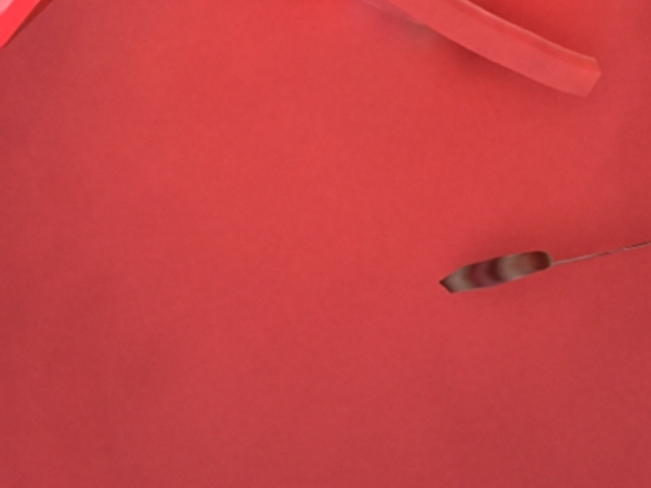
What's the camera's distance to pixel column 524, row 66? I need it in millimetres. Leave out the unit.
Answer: 600
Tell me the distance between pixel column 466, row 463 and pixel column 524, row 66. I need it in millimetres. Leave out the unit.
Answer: 87
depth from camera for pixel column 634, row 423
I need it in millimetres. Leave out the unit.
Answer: 646
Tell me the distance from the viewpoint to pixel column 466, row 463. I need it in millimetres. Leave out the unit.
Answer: 645
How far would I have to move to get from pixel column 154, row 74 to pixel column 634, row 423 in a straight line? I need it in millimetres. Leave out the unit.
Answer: 119
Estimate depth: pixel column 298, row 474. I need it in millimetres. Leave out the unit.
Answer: 645
